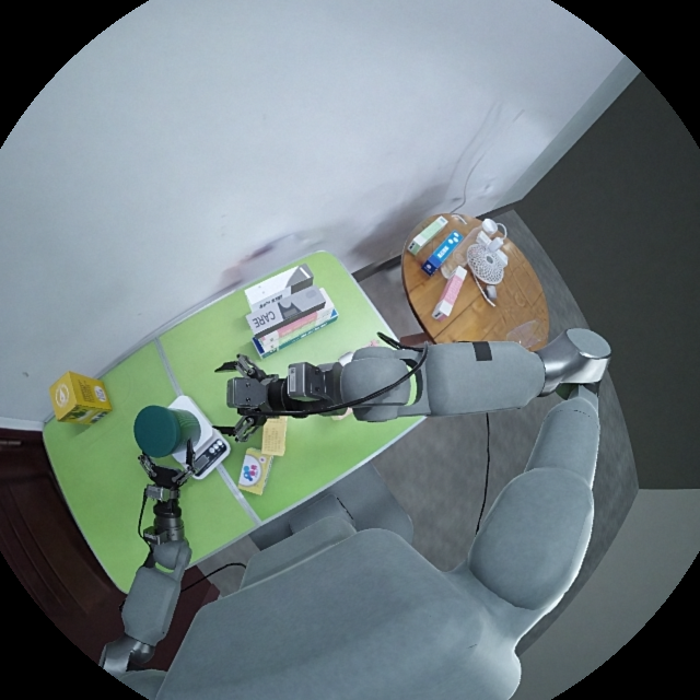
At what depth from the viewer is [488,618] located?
0.11 metres

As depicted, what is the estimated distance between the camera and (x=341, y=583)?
0.589 ft

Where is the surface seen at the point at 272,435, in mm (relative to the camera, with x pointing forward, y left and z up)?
(554, 163, -182)

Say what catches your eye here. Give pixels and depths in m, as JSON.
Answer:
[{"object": "green canister", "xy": [158, 443], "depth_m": 0.427}, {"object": "pink box", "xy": [441, 315], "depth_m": 0.800}, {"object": "green tin", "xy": [193, 426], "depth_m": 0.539}, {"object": "yellow box", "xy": [70, 397], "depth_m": 0.420}, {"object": "blue box", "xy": [433, 263], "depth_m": 0.824}, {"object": "white fan guard", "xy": [494, 266], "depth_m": 0.894}]

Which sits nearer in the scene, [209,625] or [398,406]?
[209,625]

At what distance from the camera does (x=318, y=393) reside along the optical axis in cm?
32.8

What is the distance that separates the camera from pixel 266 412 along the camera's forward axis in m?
0.32

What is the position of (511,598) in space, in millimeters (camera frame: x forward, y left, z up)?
(118, -117, -180)

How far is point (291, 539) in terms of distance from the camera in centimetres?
36.8

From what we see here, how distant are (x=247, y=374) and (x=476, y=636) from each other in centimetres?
43.0

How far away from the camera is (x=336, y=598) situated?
0.526 feet

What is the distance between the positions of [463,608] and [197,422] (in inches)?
25.00

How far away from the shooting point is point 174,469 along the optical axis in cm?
47.4

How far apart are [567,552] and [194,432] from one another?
660 millimetres

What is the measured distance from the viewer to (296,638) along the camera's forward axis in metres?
0.12

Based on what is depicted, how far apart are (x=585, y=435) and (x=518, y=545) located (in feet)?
0.54

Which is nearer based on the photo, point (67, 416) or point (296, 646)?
point (296, 646)

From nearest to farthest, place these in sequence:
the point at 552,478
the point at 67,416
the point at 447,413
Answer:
the point at 552,478, the point at 447,413, the point at 67,416
